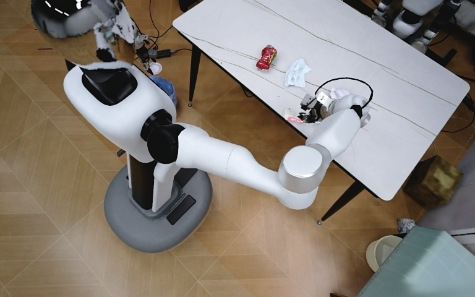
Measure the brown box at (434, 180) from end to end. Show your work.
Actual size ≈ 32.1 cm
Edge pixels: (418, 203), (447, 162)
Apparent size = sqrt((447 - 418)^2 + (203 - 162)^2) = 50 px
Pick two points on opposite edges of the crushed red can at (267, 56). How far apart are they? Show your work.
Actual size ≈ 12.2 cm
Edge pixels: (261, 70), (272, 46)
Apparent size = sqrt((272 - 261)^2 + (70 - 46)^2) = 26 px
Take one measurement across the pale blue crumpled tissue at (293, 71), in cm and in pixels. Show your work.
Actual size ≈ 8.3 cm
Edge pixels: (287, 69), (304, 76)
Apparent size = sqrt((304 - 287)^2 + (76 - 69)^2) = 18 px
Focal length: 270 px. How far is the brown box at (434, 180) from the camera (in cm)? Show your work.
Distance from the camera = focal length * actual size / apparent size = 270 * 32.1 / 50 = 173.3 cm
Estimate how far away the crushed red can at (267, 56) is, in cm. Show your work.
Distance from the camera = focal length * actual size / apparent size = 270 * 12.2 / 26 = 126.7 cm
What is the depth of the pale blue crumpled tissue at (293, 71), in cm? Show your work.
Distance from the camera = focal length * actual size / apparent size = 270 * 8.3 / 18 = 124.5 cm
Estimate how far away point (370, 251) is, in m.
1.64
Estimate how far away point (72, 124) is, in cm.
196.2
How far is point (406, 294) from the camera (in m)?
1.28
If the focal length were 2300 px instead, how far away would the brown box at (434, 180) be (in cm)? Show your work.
Distance from the camera = focal length * actual size / apparent size = 2300 * 32.1 / 50 = 1476.6 cm
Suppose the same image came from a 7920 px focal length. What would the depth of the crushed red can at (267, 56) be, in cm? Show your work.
Distance from the camera = focal length * actual size / apparent size = 7920 * 12.2 / 26 = 3716.3 cm
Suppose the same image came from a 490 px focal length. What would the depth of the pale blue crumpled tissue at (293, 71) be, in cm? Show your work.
Distance from the camera = focal length * actual size / apparent size = 490 * 8.3 / 18 = 225.9 cm
